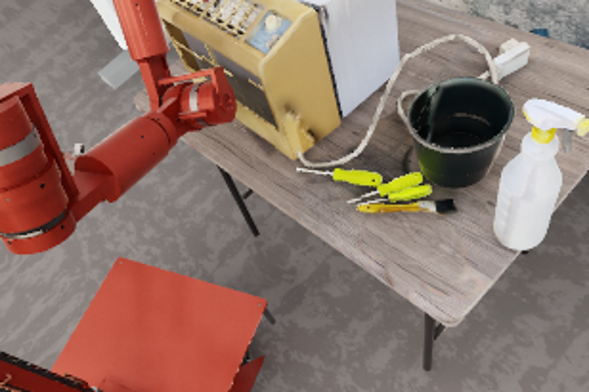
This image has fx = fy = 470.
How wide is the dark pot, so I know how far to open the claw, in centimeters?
14.4 centimeters.
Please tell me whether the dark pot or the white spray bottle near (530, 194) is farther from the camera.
The dark pot.
